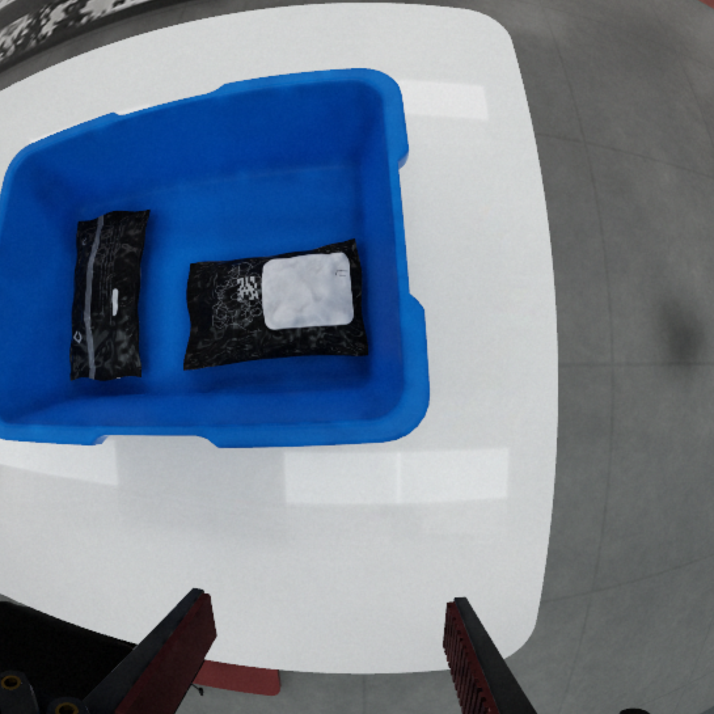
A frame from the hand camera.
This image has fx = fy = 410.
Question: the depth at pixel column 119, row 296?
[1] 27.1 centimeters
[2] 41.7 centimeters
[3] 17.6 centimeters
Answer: 1

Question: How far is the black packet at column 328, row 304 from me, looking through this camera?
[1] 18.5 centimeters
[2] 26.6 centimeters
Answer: 2

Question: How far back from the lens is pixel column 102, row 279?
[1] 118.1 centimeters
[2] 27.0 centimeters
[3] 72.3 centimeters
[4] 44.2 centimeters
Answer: 2

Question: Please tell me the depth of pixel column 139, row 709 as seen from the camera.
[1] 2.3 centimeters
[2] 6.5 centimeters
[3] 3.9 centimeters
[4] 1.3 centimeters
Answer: 2

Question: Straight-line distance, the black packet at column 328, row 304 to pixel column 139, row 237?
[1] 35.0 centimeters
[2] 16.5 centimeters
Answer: 2

